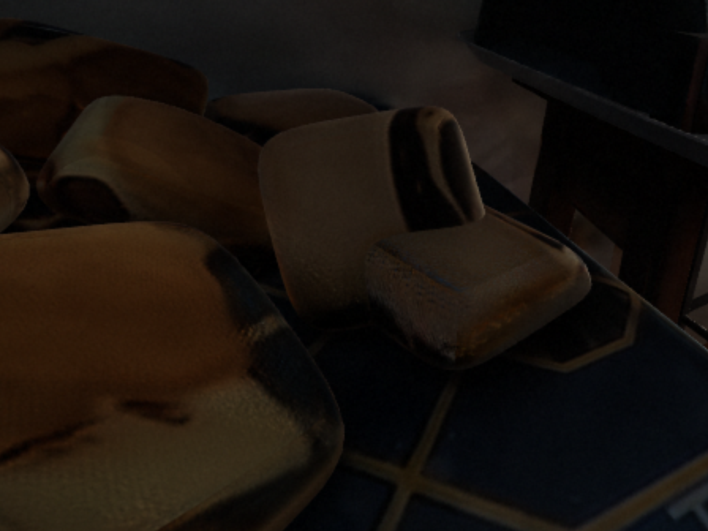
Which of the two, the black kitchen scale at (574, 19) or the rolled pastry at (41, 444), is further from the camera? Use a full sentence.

Ranking the black kitchen scale at (574, 19) and the rolled pastry at (41, 444) by depth, the farther comes out as the black kitchen scale.

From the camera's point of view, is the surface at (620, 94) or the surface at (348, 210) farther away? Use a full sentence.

Comparing the surface at (620, 94) and the surface at (348, 210), the more distant object is the surface at (620, 94).

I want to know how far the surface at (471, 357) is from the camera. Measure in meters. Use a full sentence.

The depth at the surface at (471, 357) is 0.213 m.

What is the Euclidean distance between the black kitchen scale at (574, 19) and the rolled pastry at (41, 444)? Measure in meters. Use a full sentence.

The distance of the black kitchen scale at (574, 19) from the rolled pastry at (41, 444) is about 0.391 m.

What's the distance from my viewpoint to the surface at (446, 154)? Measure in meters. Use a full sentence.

The camera sees the surface at (446, 154) at a depth of 0.238 m.

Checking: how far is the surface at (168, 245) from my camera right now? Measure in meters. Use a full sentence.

The surface at (168, 245) sits 0.238 m from the camera.

